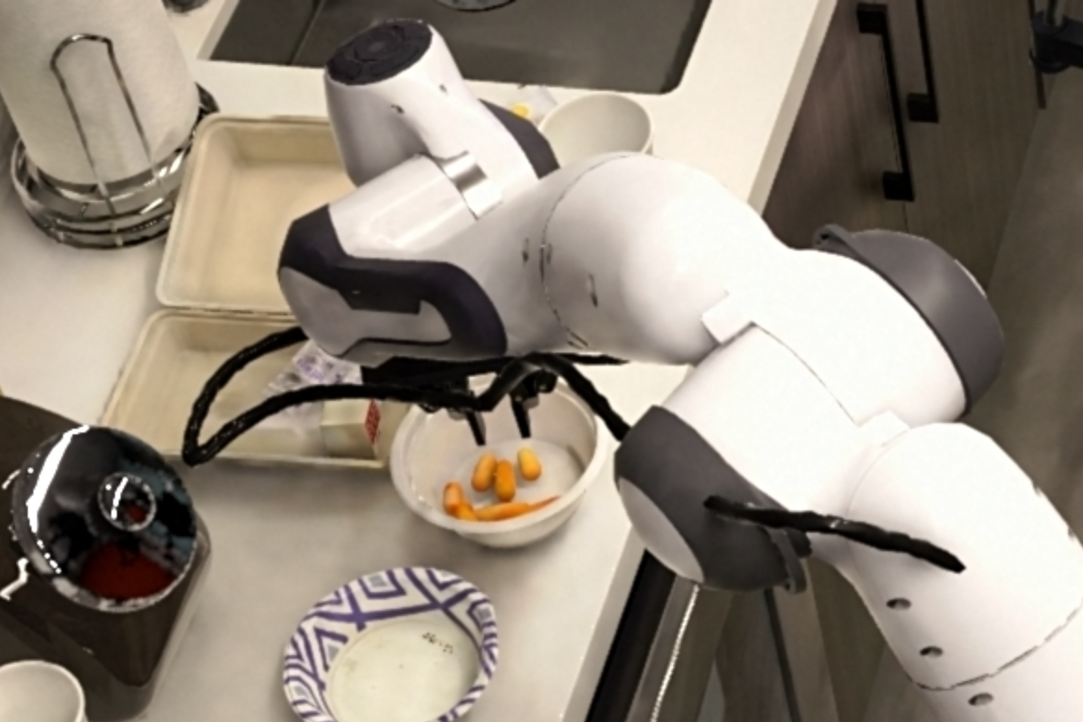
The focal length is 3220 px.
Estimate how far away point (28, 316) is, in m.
2.473
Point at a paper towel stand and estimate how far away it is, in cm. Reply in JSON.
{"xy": [34, 210], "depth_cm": 251.6}
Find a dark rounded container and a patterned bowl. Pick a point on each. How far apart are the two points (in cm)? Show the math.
Dark rounded container: at (141, 511), depth ≈ 210.4 cm
Patterned bowl: at (418, 676), depth ≈ 220.4 cm
Offset across the image ≈ 20.1 cm
Depth offset = 220.4 - 210.4 = 10.0 cm
Total distance = sqrt(offset across the image^2 + depth offset^2) = sqrt(20.1^2 + 10.0^2) = 22.5 cm
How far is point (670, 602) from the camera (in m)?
2.286
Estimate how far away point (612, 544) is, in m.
2.256
